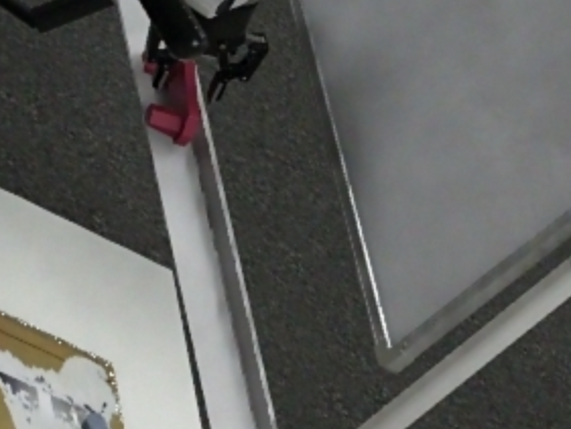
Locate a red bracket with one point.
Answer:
[185,80]

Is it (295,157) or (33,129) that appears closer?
(33,129)

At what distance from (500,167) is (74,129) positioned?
5.735 ft

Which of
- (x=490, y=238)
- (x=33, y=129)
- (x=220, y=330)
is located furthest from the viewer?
(x=33, y=129)

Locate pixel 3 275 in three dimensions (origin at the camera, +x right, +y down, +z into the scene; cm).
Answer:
(-29.4, 6.3, 395.6)

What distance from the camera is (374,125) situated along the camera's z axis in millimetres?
4258

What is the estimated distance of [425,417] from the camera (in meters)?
5.96

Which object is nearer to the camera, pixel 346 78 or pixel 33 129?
pixel 346 78

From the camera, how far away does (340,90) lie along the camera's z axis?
432.6cm

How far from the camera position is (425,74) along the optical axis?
4.23 m

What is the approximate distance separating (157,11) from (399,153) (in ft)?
3.76

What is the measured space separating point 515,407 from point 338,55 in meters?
1.92

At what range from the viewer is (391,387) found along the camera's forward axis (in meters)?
5.94

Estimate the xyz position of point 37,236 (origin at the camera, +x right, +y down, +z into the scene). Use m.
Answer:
(-0.263, 0.024, 4.046)

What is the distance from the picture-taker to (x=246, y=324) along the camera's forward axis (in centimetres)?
430.9

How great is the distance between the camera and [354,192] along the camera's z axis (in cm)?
423.9

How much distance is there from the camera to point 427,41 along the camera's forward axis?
4.25 meters

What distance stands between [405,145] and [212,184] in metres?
0.33
